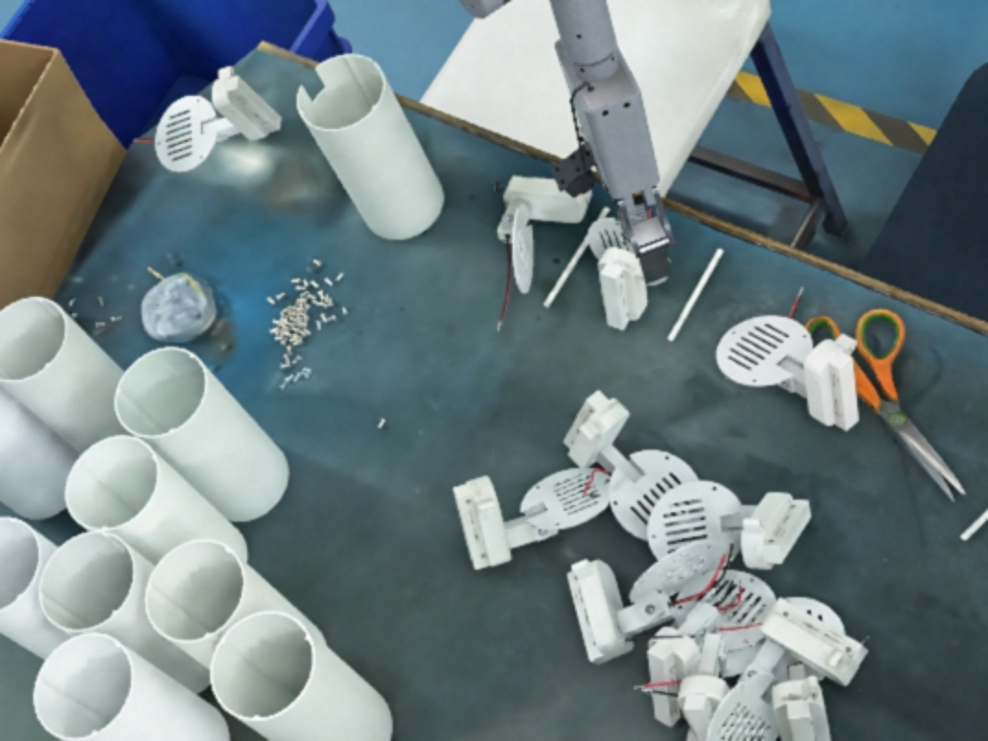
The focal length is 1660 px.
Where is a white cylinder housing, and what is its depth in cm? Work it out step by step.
Position in the image: (275, 649)
Endpoints: (263, 736), (336, 654)
Size in pixels = √((336 − 263)² + (736 − 654)²) = 110 px
Physical size ≈ 8.4 cm
Distance = focal length × physical size ÷ size in pixels = 1660 × 8.4 ÷ 110 = 126.8 cm
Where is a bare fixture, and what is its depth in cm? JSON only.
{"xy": [699, 616], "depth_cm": 132.1}
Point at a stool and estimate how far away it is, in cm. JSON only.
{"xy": [714, 24], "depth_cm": 195.7}
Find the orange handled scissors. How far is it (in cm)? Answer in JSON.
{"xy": [929, 463], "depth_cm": 137.6}
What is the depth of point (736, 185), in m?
2.53
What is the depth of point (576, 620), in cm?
140.1
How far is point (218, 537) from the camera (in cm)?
145.3
